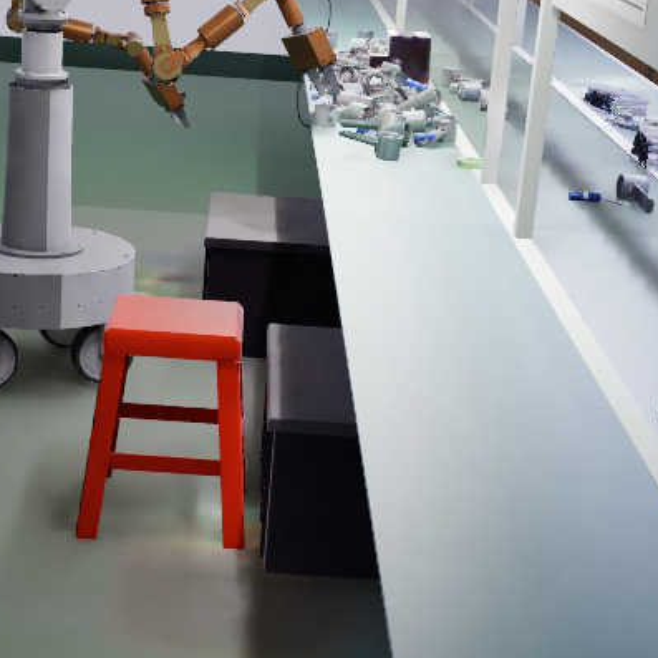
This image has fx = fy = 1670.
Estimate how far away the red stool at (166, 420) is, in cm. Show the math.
Physical size ≈ 30.1 cm
Opposite edges: (94, 416), (243, 426)
Apparent size = √((243 − 94)² + (426 − 416)²) = 149 px
Distance = focal length × physical size / apparent size = 1670 × 30.1 / 149 = 337.4 cm
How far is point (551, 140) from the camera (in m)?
3.972
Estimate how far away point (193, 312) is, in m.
3.487
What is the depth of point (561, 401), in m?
2.106
